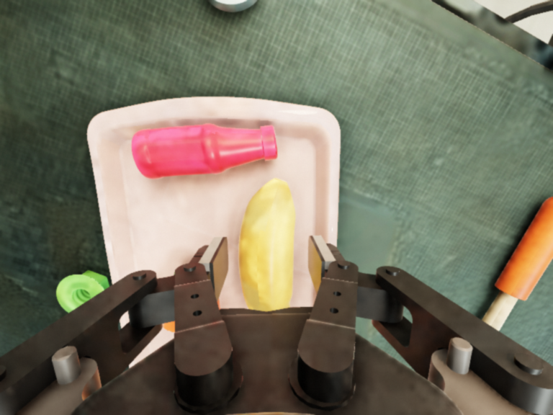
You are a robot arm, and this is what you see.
how far away is the surface at [122, 342] from the camera in this shot
(in cm) Reply in plain English.
Close to 9.7 centimeters.
Where along the depth axis is the yellow toy near [260, 267], counting from the camera in cm? Reply in plain English.
Somewhere near 15.3 centimeters.
what depth is the toy stick near [531, 263] at
(in cm) Reply in plain English.
18.3 centimeters from the camera.
Is the surface at [419, 118] less than 30 centimeters away from where the picture was taken?
yes
Need depth of the surface at [112, 199] from the camera. (in cm) Reply in plain English.
16.9 centimeters.
Please tell me the depth of the surface at [99, 1] as seen from the camera. (in cm) Reply in plain English.
Its depth is about 15.1 centimeters.
Estimate depth: the surface at [505, 22]. (in cm) Reply in plain English.
It's roughly 16.2 centimeters from the lens.
Distance from the toy stick near [531, 263] to the yellow toy near [260, 267] in cm? Reply in plain English.
Just about 18.6 centimeters.
